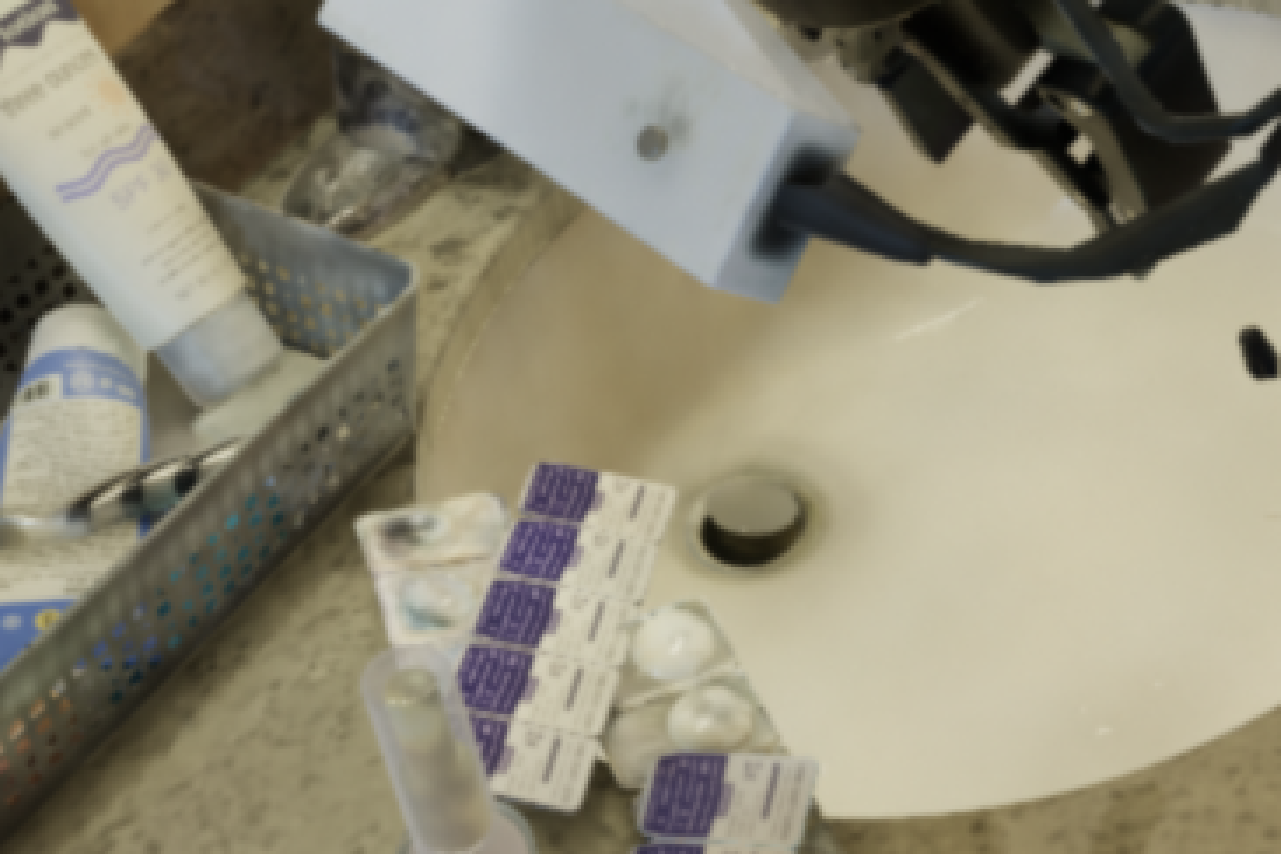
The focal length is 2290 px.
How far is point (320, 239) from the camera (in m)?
0.72
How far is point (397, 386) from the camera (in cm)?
71.6
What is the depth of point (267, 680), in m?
0.68
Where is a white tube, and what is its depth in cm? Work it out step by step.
Location: (12, 19)
Edge pixels: (41, 227), (163, 145)
Size in the image = √((163 − 41)² + (227 − 145)²) = 147 px
Real size ≈ 4.8 cm
Distance = focal length × real size ÷ size in the image = 2290 × 4.8 ÷ 147 = 74.8 cm
